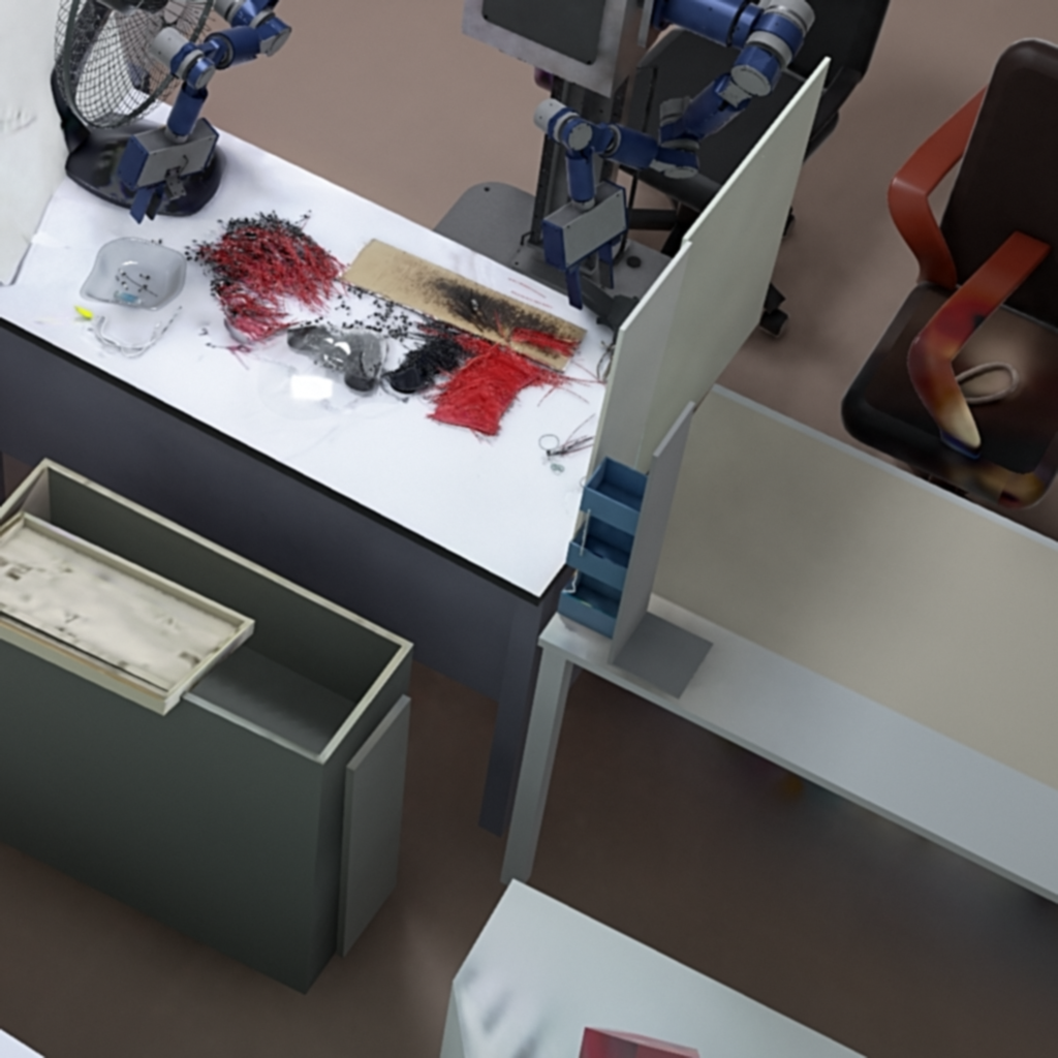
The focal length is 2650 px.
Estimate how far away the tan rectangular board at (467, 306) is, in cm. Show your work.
True size ≈ 41.8 cm
Edge pixels: (352, 258), (575, 351)
Apparent size = sqrt((575 - 352)^2 + (351 - 258)^2) = 242 px
Depth = focal length * true size / apparent size = 2650 * 41.8 / 242 = 457.7 cm
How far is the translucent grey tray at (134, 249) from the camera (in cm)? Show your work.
True size ≈ 15.3 cm
Edge pixels: (93, 266), (184, 280)
Apparent size = sqrt((184 - 93)^2 + (280 - 266)^2) = 92 px
Depth = focal length * true size / apparent size = 2650 * 15.3 / 92 = 440.7 cm
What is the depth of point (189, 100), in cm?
415.5
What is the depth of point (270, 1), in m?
4.392
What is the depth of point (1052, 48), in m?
4.699
